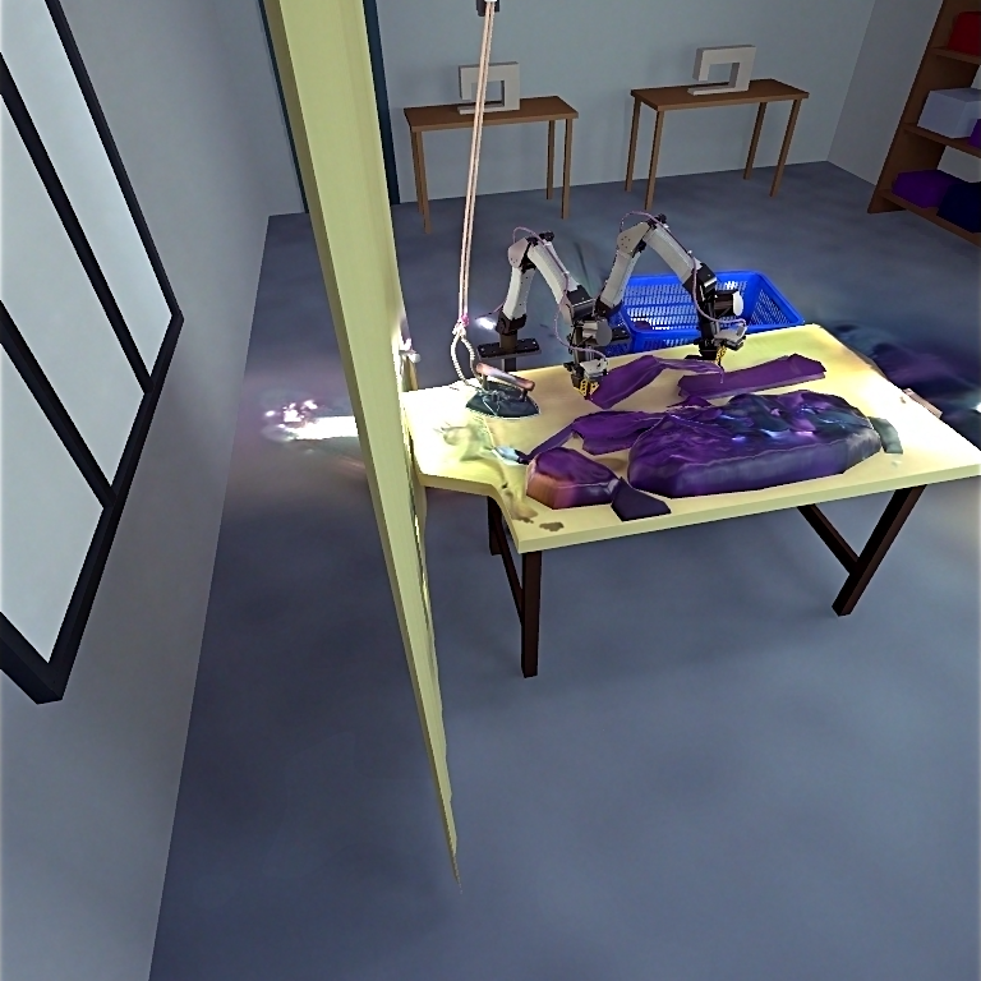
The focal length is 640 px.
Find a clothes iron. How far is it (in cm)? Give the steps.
Pixel: (516, 401)
Opposite edges: (470, 384), (539, 407)
Size in the image = sqrt((539 - 470)^2 + (407 - 384)^2) = 73 px
True size: about 22.1 cm
Depth = focal length * true size / size in the image = 640 * 22.1 / 73 = 193.8 cm
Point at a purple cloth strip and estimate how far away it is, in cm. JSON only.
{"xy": [644, 373], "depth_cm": 182.0}
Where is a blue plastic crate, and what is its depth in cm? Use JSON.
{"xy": [623, 318], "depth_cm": 231.6}
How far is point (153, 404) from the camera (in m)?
2.026
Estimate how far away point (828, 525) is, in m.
2.257
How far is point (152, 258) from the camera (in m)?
2.266
